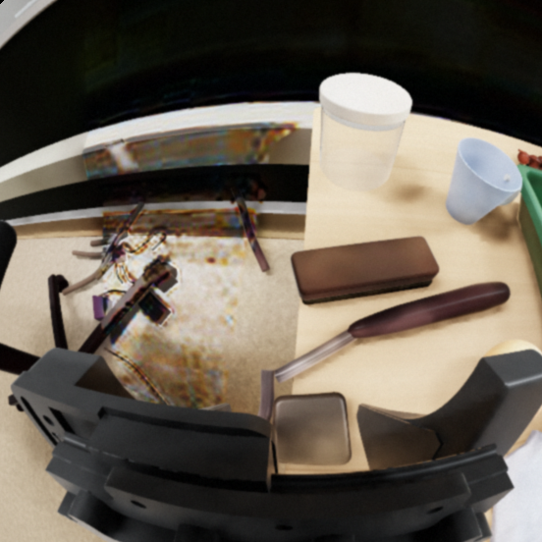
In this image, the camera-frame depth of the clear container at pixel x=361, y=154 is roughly 9.0 in.
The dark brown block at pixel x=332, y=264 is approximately 1.7 in in width.
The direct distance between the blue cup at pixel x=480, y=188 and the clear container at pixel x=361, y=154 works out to 4.4 in.
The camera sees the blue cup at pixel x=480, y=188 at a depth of 7.8 in.
